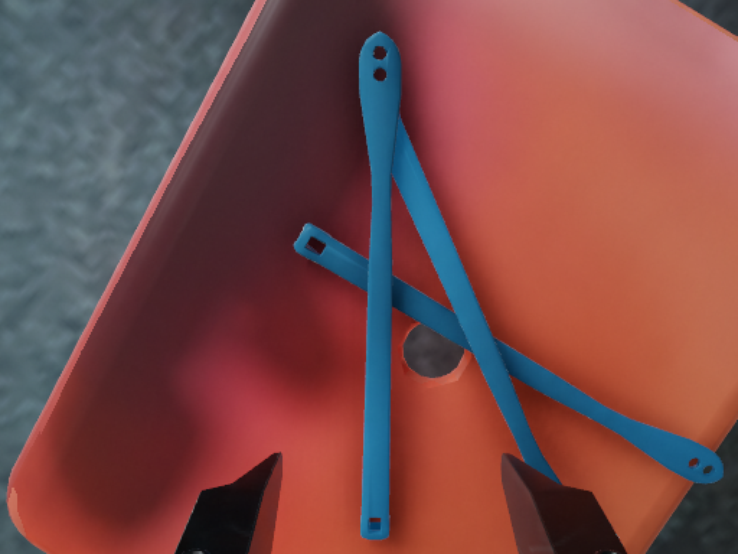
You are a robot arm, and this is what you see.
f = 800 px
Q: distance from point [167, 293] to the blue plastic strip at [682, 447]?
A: 15.3 cm.
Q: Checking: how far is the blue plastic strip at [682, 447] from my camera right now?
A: 22.9 cm.
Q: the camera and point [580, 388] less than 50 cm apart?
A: Yes.
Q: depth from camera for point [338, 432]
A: 23.2 cm.
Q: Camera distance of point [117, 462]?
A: 23.4 cm.
